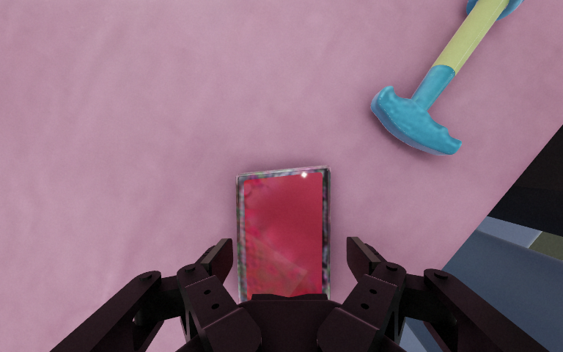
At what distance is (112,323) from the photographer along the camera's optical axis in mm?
62

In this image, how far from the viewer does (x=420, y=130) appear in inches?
5.42

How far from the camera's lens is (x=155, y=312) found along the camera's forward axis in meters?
0.084

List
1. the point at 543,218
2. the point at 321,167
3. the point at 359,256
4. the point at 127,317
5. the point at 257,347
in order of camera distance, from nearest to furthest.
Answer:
the point at 257,347 < the point at 127,317 < the point at 359,256 < the point at 321,167 < the point at 543,218

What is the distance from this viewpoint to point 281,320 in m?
0.062

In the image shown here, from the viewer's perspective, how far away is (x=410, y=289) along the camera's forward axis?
8.2 centimetres

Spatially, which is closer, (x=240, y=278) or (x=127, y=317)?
(x=127, y=317)

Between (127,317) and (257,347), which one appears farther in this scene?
(127,317)

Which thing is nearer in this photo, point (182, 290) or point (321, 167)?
point (182, 290)

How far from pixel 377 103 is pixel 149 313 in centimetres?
18.8

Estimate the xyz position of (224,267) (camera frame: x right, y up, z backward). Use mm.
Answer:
(-37, -60, -120)

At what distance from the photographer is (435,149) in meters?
0.139

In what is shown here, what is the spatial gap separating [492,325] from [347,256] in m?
0.078

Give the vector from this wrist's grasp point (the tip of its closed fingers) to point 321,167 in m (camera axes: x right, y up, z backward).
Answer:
(0.027, 0.062, -0.006)

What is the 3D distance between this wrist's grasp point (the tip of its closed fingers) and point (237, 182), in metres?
0.066

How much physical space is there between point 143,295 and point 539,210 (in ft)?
1.626

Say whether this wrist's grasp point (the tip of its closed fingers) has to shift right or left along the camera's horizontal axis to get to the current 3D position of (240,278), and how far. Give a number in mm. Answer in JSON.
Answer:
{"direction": "left", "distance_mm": 42}

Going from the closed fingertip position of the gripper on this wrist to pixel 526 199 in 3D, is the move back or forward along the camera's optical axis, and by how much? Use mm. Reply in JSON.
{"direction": "forward", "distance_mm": 133}

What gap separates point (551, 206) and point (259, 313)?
1.410 feet

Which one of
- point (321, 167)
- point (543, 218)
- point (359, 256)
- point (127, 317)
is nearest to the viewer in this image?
point (127, 317)

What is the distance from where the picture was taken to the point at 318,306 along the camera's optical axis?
2.67 inches

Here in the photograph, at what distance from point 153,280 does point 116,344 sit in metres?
0.025

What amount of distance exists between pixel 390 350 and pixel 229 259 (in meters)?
0.105

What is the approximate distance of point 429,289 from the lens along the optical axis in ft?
0.262

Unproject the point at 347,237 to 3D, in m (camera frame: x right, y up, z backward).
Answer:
(0.048, -0.045, -0.131)

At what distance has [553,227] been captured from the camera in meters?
0.290

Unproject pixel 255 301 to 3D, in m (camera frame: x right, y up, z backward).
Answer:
(-0.010, -0.049, -0.071)
